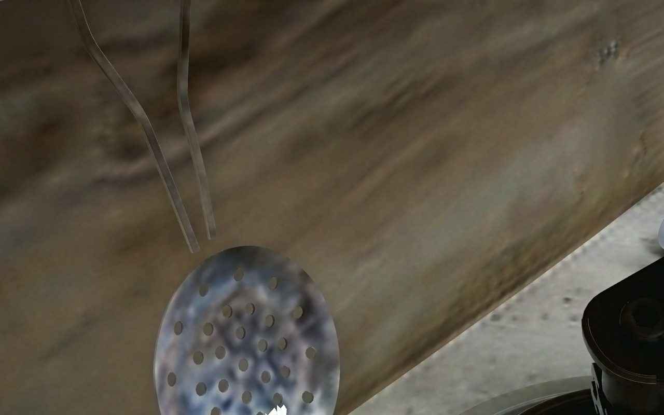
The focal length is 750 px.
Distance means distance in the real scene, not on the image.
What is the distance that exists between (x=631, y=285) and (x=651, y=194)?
0.262 m

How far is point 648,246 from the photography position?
0.289 m

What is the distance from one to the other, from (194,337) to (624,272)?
18.7cm

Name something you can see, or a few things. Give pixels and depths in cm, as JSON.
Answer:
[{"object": "silver perforated skimmer", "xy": [321, 385], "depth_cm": 17.0}]

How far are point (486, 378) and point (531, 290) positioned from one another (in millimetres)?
53

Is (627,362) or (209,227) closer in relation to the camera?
(627,362)

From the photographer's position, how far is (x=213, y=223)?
15.0cm

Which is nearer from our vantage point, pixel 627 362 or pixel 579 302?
pixel 627 362

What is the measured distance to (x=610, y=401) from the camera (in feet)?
0.312

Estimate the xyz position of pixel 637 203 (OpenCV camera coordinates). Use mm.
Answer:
(132, -2, 322)

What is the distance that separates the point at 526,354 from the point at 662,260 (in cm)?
16.7

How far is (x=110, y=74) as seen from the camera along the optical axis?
12.8 cm

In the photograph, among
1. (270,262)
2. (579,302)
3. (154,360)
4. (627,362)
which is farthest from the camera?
(579,302)

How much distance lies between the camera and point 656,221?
0.999 feet

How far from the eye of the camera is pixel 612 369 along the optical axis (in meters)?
0.081

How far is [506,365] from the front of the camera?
0.796 ft

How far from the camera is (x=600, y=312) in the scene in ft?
0.278

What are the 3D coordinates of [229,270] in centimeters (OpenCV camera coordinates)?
(-2.2, 1.3, 15.6)
